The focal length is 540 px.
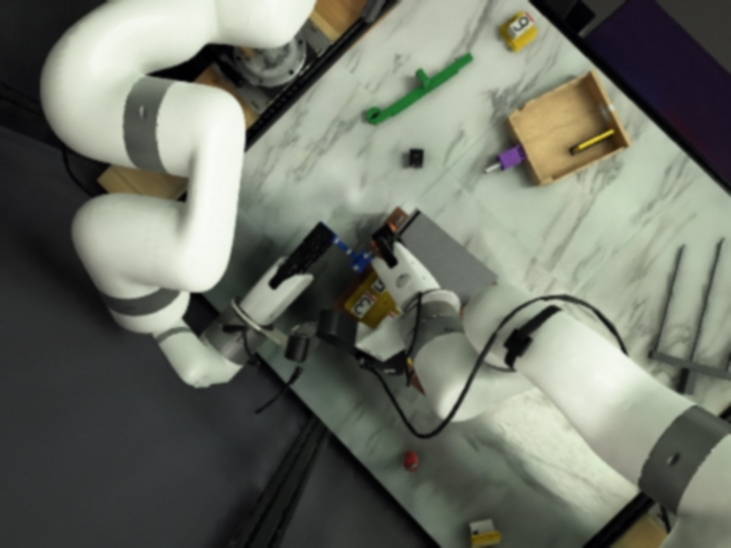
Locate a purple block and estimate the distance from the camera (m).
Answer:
[511,157], 0.913 m

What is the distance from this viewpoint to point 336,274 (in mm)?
954

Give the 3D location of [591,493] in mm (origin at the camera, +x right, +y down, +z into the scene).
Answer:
(385, 373, 925)

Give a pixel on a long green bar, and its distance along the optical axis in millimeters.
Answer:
(394,110), 942 millimeters

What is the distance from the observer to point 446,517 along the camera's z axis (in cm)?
93.6

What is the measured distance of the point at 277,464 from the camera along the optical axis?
73.7cm

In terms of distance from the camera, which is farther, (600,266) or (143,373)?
(600,266)

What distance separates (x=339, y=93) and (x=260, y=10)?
405 millimetres

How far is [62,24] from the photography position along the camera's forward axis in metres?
0.823

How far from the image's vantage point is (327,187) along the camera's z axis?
958 millimetres

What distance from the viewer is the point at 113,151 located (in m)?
0.504

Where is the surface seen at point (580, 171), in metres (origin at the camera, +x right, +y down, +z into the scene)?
(0.371, -0.176, 0.937)

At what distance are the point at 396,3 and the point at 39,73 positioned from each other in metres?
0.603

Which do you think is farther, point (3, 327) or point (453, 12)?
point (453, 12)

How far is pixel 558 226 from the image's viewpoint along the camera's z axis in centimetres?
93.7

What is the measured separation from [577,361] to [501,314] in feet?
0.276

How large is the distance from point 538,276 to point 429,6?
1.676ft

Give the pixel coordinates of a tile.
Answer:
[526,32]

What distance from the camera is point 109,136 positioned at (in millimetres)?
493

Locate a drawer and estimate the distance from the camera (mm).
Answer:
(558, 132), 937 mm

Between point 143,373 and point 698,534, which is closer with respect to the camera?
point 698,534
